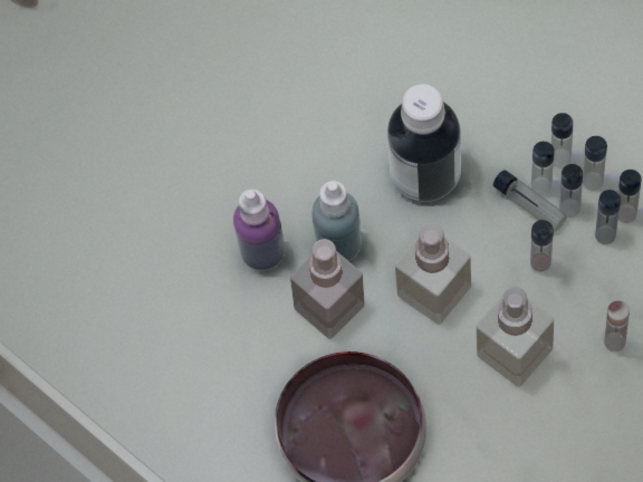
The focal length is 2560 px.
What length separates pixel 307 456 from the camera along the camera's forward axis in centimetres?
167.3

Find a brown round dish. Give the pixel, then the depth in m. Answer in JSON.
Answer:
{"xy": [360, 417], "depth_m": 1.682}

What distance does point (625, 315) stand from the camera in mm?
1644

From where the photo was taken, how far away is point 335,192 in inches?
65.18

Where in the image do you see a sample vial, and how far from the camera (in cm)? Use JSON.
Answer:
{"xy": [592, 174], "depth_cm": 171.9}

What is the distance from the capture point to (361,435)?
1.677m

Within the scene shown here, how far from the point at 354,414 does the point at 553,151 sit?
0.218m

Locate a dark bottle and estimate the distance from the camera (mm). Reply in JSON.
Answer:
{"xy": [428, 162], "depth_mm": 1690}

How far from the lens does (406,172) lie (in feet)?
5.607

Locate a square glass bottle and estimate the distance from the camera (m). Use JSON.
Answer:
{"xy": [413, 270], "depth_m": 1.670}

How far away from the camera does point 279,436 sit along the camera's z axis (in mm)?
1666

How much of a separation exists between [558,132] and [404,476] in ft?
0.827

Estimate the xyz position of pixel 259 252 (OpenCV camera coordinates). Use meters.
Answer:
(-0.041, 0.008, 1.703)

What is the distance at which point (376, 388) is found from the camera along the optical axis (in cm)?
169.0

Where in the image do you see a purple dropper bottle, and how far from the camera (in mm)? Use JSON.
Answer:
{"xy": [260, 253], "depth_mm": 1704}

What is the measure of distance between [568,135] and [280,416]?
269mm

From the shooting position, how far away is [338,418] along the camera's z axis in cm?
168.3

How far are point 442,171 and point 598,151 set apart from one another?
105mm

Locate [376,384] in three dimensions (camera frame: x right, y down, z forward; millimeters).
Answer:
(37, 95, 1692)
